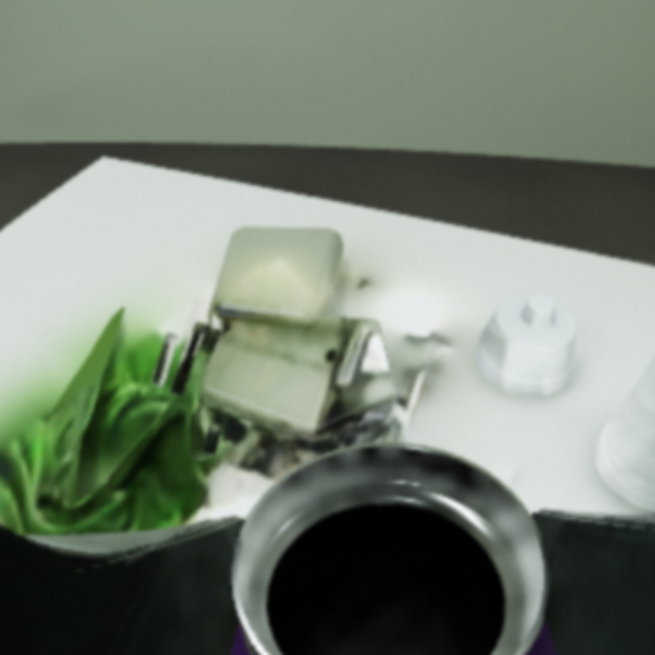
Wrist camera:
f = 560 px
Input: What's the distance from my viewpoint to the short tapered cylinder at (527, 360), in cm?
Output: 51.9
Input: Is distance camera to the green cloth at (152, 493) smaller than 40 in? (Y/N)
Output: Y
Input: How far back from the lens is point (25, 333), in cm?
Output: 60.7
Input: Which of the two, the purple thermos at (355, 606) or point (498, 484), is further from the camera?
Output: purple thermos at (355, 606)
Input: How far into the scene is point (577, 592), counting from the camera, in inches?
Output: 3.4
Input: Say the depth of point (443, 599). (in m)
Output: 0.186
